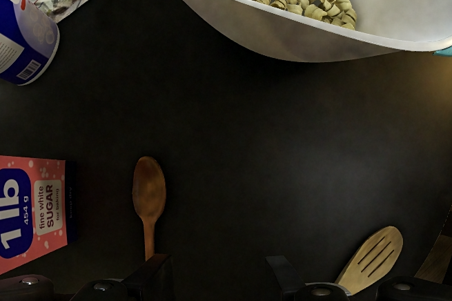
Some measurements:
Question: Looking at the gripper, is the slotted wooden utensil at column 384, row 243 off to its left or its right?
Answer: Right, judging by the image.

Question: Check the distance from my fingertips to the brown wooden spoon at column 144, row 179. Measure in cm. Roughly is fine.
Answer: 19 cm.

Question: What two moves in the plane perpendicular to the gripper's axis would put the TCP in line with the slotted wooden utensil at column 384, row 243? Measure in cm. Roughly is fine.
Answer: It's 19 cm right and 3 cm down in the gripper's frame.

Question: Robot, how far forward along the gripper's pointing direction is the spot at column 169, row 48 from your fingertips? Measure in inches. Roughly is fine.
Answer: It's 6 in.

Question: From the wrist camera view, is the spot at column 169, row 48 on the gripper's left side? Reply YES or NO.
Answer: YES

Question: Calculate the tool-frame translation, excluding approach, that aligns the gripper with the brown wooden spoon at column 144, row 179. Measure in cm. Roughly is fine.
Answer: Go 9 cm left and 5 cm up.

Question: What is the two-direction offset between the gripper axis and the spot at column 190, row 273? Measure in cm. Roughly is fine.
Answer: The sideways and vertical offset from the gripper's axis to the spot at column 190, row 273 is 4 cm left and 6 cm down.

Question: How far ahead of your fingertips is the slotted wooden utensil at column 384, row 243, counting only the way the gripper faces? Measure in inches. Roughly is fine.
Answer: 6 in or so.

